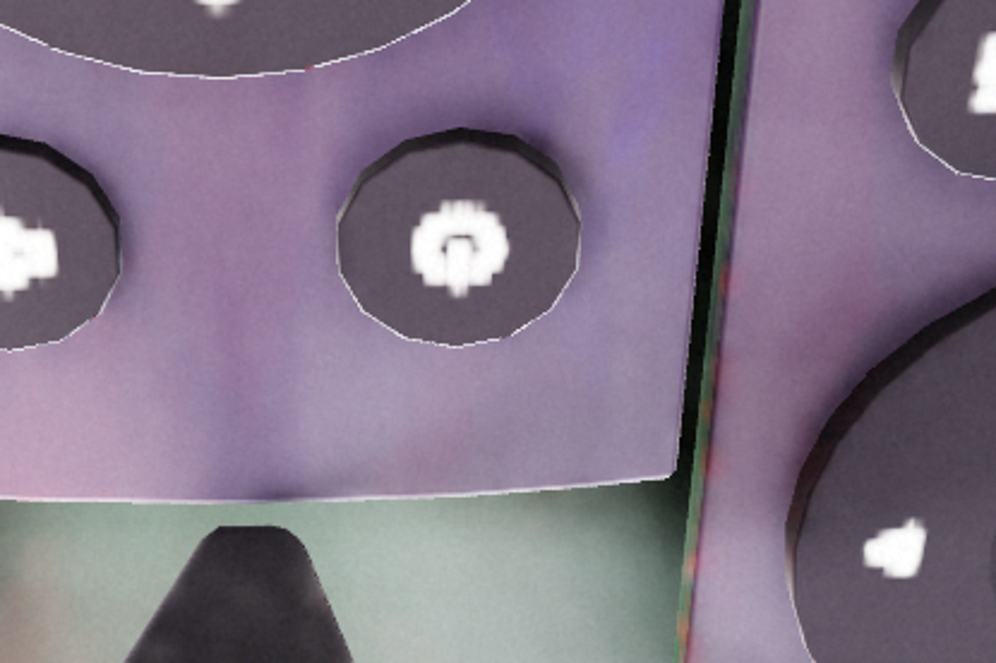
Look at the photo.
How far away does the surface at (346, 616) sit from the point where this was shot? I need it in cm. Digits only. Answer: 11.7
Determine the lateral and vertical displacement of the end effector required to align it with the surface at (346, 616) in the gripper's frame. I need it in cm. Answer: 0.5 to the right, 1.5 down
